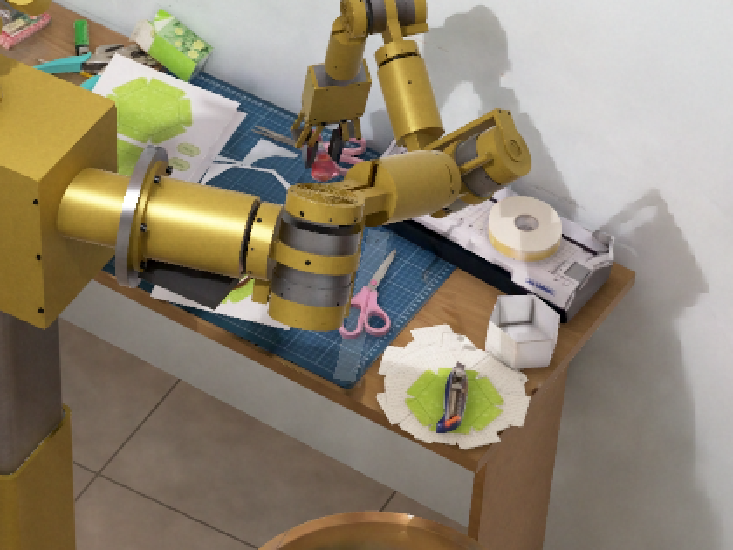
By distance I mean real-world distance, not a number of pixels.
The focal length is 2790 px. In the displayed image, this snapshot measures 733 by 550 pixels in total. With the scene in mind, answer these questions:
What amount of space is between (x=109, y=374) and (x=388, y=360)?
1.08 metres

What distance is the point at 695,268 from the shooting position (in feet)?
13.25

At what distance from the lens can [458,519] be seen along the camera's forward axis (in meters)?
4.70

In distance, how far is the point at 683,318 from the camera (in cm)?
411.4

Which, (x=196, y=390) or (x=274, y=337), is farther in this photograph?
(x=196, y=390)

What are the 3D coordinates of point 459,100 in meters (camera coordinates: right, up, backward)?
(0.137, 0.256, -4.110)

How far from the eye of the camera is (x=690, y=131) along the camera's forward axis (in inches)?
153.17

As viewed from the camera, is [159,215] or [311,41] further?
[311,41]

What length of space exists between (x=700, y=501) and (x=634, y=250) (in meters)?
0.47

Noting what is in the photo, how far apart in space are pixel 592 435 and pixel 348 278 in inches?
43.63

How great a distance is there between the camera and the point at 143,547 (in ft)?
15.18

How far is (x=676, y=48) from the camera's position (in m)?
3.81

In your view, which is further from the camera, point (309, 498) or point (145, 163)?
point (309, 498)

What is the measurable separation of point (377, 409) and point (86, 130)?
2.361 ft

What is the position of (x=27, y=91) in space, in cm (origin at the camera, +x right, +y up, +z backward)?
(-41.5, 22.4, -340.9)

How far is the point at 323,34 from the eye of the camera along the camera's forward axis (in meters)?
4.19

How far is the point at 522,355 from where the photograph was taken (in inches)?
154.56
